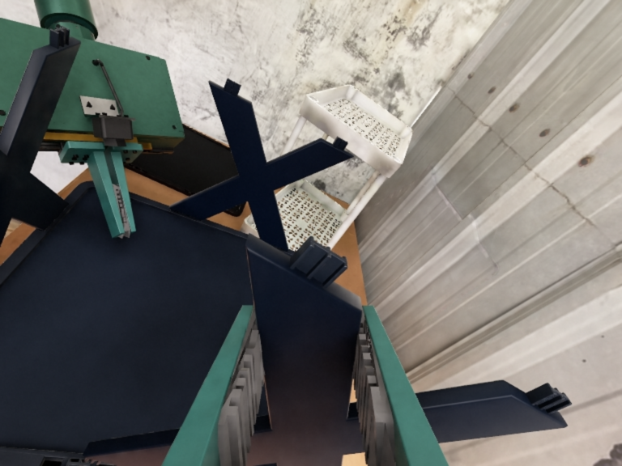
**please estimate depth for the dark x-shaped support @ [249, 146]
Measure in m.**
Along the camera's viewing axis, the dark x-shaped support @ [249, 146] is 0.310 m out.

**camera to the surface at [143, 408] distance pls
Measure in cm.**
The surface at [143, 408] lies at roughly 22.1 cm from the camera.

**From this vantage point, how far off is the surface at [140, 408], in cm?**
Measured from the camera, the surface at [140, 408] is 22.1 cm away.

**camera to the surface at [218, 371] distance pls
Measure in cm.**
The distance from the camera to the surface at [218, 371] is 7.8 cm.

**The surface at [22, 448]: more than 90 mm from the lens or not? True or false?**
True

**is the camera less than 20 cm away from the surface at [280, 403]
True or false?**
True

